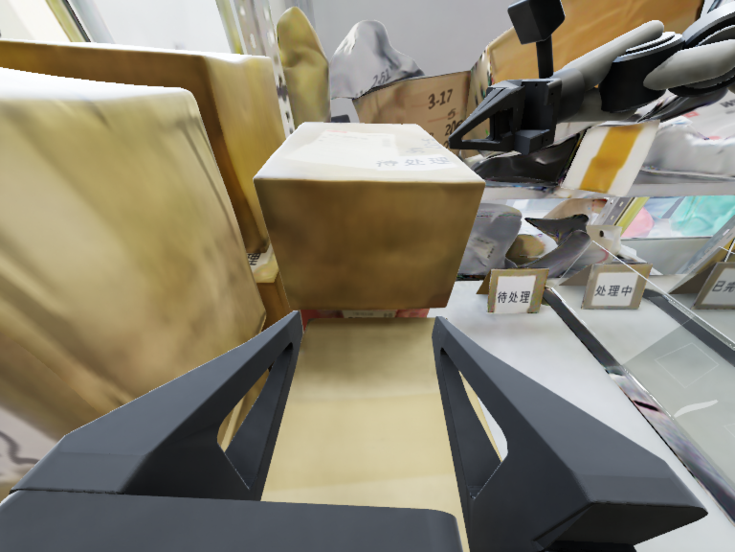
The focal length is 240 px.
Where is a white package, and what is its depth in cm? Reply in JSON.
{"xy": [604, 149], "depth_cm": 40.8}
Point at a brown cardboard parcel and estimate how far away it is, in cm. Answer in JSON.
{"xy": [342, 220], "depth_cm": 15.1}
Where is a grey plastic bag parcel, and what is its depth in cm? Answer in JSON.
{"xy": [361, 52], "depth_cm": 40.7}
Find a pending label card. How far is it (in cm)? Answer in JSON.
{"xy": [506, 286], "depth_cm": 46.3}
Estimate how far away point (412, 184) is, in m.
0.140
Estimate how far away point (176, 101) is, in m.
0.109
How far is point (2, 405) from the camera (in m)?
0.066
